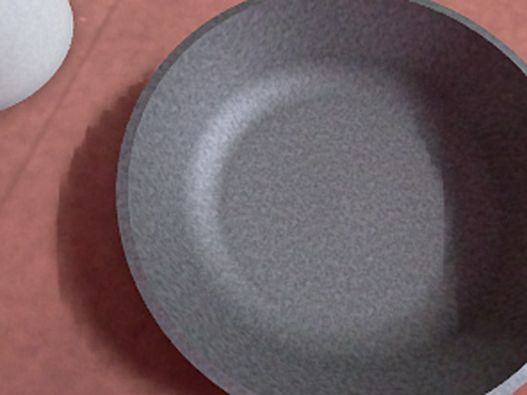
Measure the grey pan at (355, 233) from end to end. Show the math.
Actual size ~ 31.1 cm
Edge pixels: (184, 39), (526, 381)
Apparent size = sqrt((526 - 184)**2 + (381 - 39)**2) = 484 px
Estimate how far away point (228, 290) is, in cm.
24.0
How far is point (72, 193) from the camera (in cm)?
26.8
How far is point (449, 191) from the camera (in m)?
0.280
